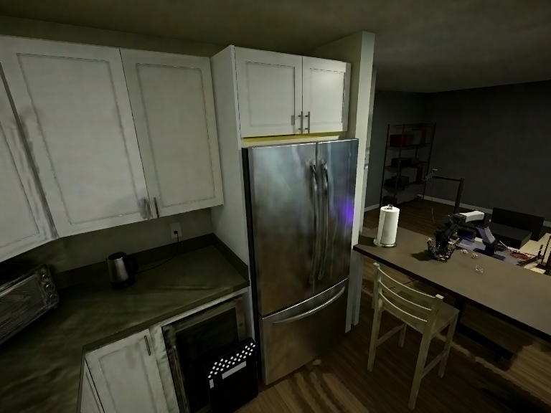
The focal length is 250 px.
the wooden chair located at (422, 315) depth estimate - 1.72 metres
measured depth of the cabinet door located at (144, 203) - 1.44 metres
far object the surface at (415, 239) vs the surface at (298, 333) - the surface at (415, 239)
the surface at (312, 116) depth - 1.63 metres
